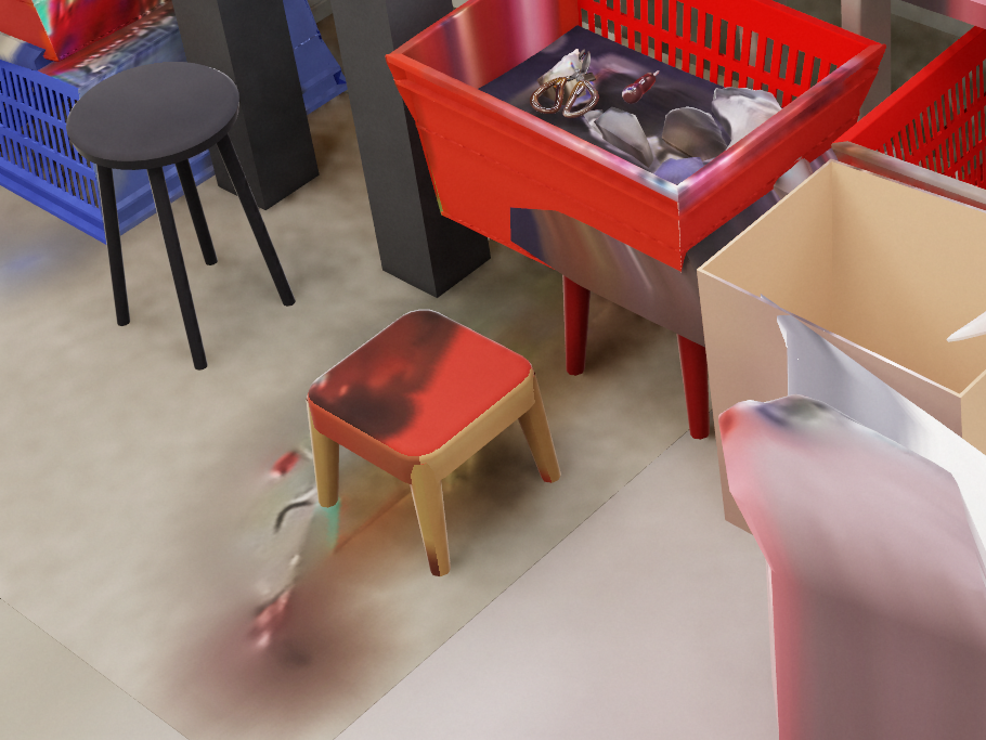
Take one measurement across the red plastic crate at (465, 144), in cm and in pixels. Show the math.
True size ≈ 62.5 cm
Edges: (415, 36), (777, 179)
Size in the image = √((777 - 415)² + (179 - 36)²) = 389 px
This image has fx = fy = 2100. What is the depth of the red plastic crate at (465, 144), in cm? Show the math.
Depth = focal length × true size / size in the image = 2100 × 62.5 / 389 = 337.4 cm
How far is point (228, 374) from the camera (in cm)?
362.5
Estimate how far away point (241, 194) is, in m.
3.594
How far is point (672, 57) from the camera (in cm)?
346.1
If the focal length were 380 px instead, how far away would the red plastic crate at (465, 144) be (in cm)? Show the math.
Depth = focal length × true size / size in the image = 380 × 62.5 / 389 = 61.1 cm
